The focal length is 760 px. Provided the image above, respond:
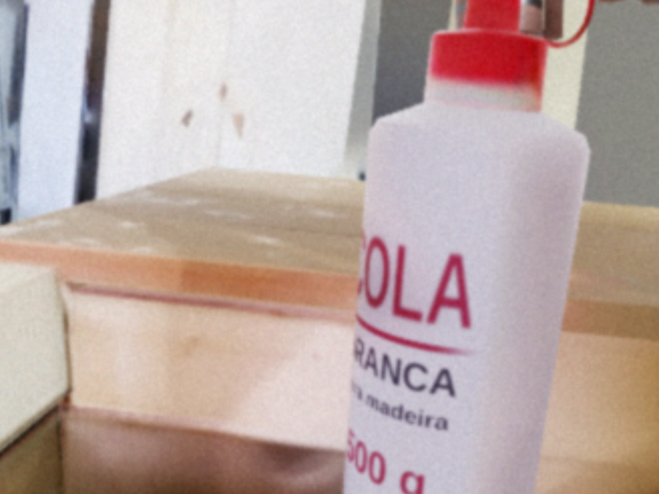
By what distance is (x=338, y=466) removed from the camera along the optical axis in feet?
0.934

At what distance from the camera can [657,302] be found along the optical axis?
0.254 metres

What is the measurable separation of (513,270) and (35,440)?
0.625 feet

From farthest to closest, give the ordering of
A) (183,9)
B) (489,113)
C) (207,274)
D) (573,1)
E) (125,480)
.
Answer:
(183,9)
(573,1)
(125,480)
(207,274)
(489,113)

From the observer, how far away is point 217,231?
0.319 m

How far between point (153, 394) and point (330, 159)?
0.839 metres

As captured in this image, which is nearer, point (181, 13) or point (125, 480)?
point (125, 480)

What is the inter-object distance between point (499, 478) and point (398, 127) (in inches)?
3.93

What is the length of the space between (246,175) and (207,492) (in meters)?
0.268

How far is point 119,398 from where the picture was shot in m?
0.285

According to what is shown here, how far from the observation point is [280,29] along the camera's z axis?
110.7 centimetres

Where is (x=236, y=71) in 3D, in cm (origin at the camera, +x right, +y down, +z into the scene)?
(-13.1, -24.6, 112.4)

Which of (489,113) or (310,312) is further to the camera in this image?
(310,312)

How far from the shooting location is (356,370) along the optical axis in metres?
0.220

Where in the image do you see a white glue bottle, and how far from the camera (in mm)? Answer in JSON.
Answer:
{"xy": [475, 302], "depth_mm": 192}

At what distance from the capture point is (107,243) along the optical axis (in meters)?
0.282

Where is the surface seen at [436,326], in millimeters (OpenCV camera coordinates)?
(28, 21, 195)

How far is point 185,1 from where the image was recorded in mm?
1134
